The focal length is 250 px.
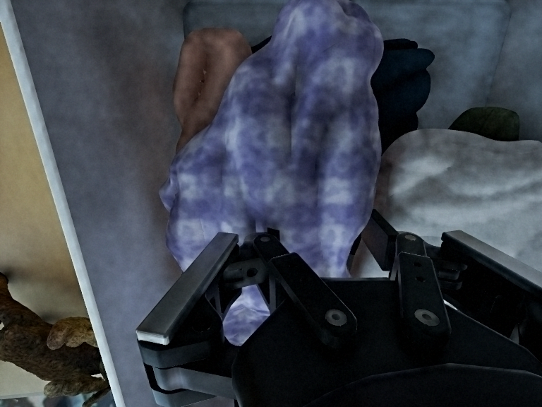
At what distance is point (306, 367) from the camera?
0.06 meters

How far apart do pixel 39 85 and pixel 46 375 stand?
1.049 feet

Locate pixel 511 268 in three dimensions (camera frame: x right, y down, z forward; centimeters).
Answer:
(8.8, 2.4, 9.1)

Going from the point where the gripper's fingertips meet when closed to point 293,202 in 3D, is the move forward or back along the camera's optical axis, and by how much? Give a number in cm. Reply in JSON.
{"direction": "back", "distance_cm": 4.0}

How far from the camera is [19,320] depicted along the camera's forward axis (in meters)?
0.25

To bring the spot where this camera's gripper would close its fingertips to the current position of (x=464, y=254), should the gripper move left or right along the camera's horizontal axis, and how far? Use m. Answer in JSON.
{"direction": "right", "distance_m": 0.050}

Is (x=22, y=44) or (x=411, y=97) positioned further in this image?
(x=411, y=97)

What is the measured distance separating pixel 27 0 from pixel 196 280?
10.9 cm

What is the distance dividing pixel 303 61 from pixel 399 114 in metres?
0.09

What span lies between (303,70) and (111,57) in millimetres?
96

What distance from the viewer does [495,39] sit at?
20.9 centimetres

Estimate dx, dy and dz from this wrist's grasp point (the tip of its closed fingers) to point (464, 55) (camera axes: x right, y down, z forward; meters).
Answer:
(0.134, -0.140, 0.043)

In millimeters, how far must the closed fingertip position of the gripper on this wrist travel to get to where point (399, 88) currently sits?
110

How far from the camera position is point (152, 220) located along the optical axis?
163 mm

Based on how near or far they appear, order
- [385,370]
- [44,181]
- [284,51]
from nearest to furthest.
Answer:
[385,370]
[284,51]
[44,181]

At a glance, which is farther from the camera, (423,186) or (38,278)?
(38,278)

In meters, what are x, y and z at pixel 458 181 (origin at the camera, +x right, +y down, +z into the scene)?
(0.116, -0.013, 0.153)

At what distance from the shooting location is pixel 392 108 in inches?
6.84

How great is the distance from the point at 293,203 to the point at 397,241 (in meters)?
0.05

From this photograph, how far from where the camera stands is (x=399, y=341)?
0.07 meters

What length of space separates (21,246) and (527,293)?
42.9cm

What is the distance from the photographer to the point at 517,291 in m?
0.09

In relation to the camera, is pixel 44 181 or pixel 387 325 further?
pixel 44 181

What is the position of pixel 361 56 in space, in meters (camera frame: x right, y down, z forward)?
(0.045, -0.072, 0.121)

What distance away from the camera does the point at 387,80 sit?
0.575 feet

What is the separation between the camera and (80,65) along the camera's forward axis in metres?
0.10

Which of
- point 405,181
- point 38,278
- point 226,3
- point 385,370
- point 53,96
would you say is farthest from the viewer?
point 38,278
